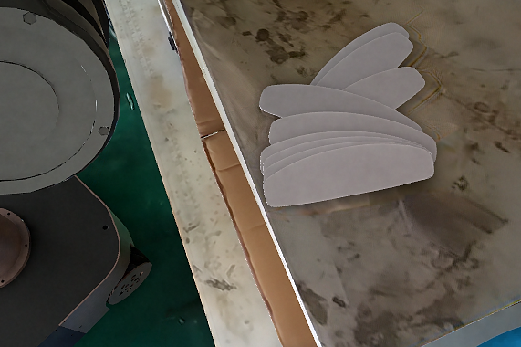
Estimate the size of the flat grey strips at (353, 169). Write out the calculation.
True size ~ 14.6 cm
Edges: (263, 187), (430, 155)
Size in pixels = sqrt((430 - 263)**2 + (187 - 155)**2) = 170 px
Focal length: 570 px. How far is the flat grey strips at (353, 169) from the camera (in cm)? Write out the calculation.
Depth = focal length * true size / size in pixels = 570 * 14.6 / 170 = 49.0 cm
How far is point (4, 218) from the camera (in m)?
1.238
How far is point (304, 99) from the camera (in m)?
0.505
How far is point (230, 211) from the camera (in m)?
0.780
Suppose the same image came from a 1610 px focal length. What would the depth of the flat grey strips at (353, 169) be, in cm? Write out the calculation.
Depth = focal length * true size / size in pixels = 1610 * 14.6 / 170 = 138.3 cm
